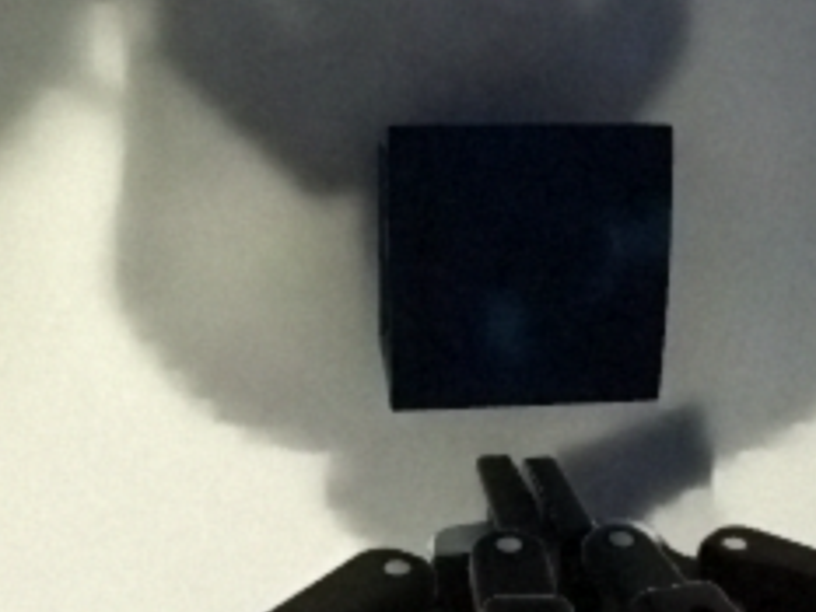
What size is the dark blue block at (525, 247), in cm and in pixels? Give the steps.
Real size ≈ 5.4 cm
Opposite edges: (525, 123), (525, 405)
Size in the image = 405 - 123 = 282 px
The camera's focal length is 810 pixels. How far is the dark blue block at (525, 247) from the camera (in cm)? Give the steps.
Distance from the camera = focal length × real size / size in the image = 810 × 5.4 / 282 = 15.5 cm
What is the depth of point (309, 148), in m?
0.195
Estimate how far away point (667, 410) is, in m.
0.211
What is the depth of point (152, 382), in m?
0.207
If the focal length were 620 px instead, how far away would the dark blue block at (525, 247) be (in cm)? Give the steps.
Distance from the camera = focal length × real size / size in the image = 620 × 5.4 / 282 = 11.9 cm
